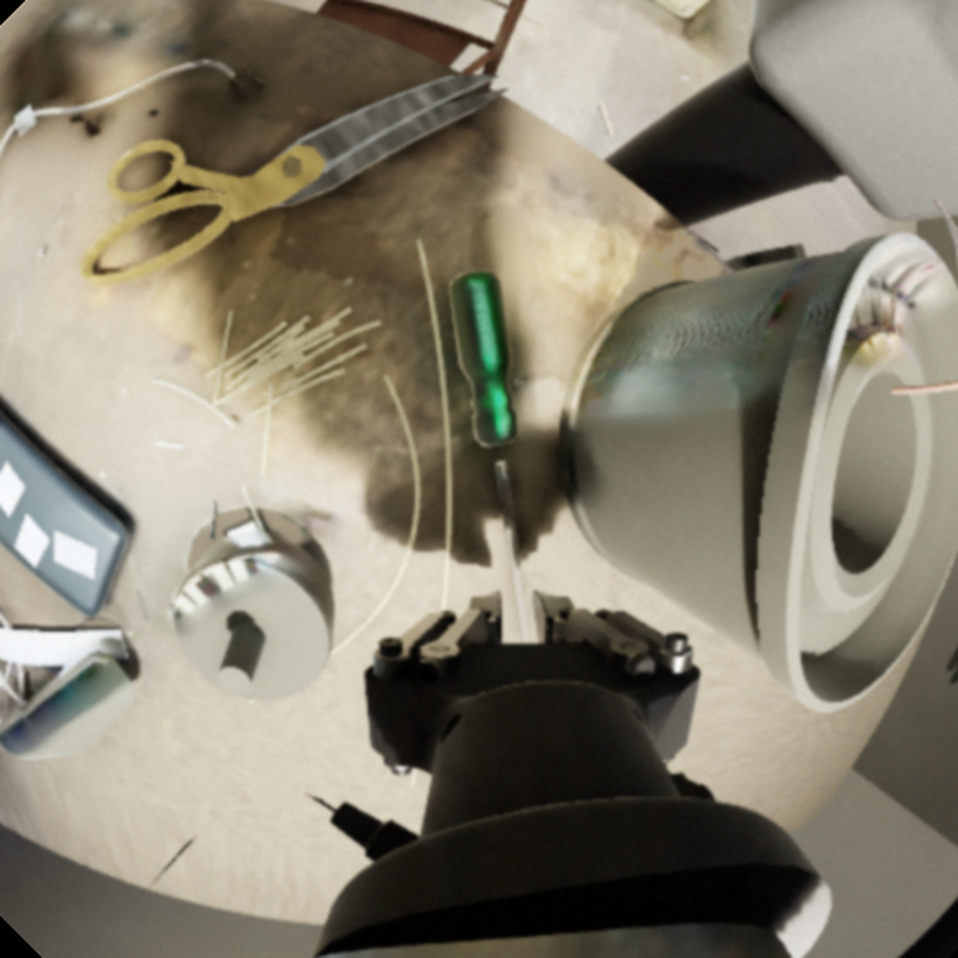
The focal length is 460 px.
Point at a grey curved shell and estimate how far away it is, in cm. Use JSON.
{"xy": [73, 731], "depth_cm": 15.6}
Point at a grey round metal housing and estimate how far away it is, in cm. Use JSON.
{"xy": [733, 387], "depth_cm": 13.5}
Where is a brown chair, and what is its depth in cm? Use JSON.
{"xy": [428, 42], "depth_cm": 64.5}
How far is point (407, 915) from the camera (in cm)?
2.7
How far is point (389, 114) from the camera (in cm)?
18.3
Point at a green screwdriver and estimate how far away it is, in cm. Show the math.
Location: (492, 358)
Edges: (473, 270), (498, 445)
Size in pixels = √((498 − 473)² + (445 − 270)²) = 177 px
Actual size ≈ 8.5 cm
Distance from the camera = focal length × actual size / size in pixels = 460 × 8.5 / 177 = 22.1 cm
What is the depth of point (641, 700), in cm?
9.8
